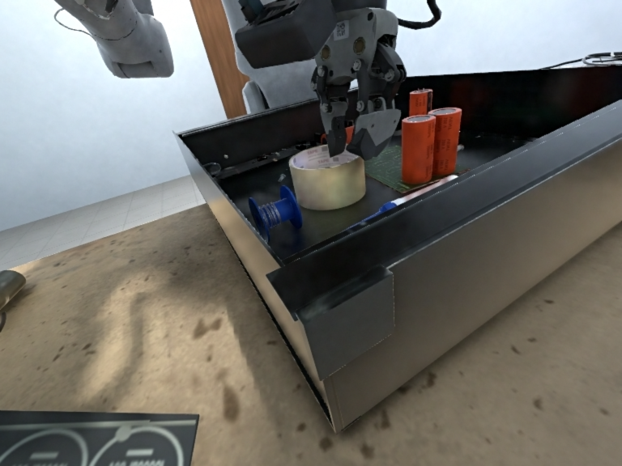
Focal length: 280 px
> i need the depth for the blue spool at (263, 221)
Say it as you would aloud.
Two hundred fifty-five millimetres.
> Checking: how far is pixel (496, 363) from my camera right now? Say it as you would aloud.
One hundred fifty-one millimetres.
> camera to the tangled cables at (619, 56) distance pls
Say it as you would aloud.
Four hundred twenty-five millimetres.
> Estimate the distance that separates pixel (496, 363) and the blue spool at (263, 221). Say it as you would aloud.
One hundred ninety-seven millimetres.
> Which of these two is further from the camera: the green circuit board at (419, 141), pixel (325, 327)?
The green circuit board at (419, 141).
> Let me check the distance from the tangled cables at (619, 56) to pixel (615, 103). Say it as you would aloud.
Three hundred eighty-five millimetres.
> Would you say pixel (615, 103) is behind pixel (573, 427), depth-wise, from the camera's view? True or false?
True.
